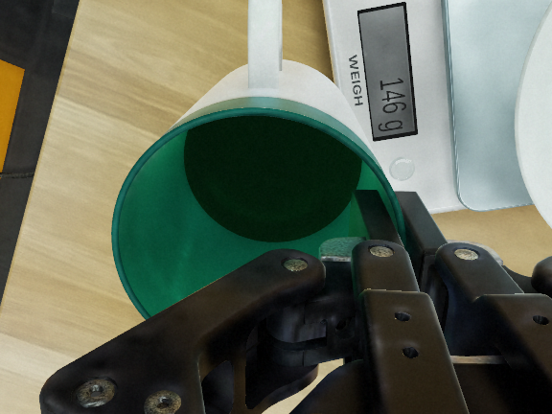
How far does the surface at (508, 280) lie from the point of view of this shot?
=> 11.0 centimeters
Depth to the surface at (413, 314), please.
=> 9.0 centimeters
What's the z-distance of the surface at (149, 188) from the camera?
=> 17.1 centimeters
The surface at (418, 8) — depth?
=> 25.9 centimeters
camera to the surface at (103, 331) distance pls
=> 35.8 centimeters
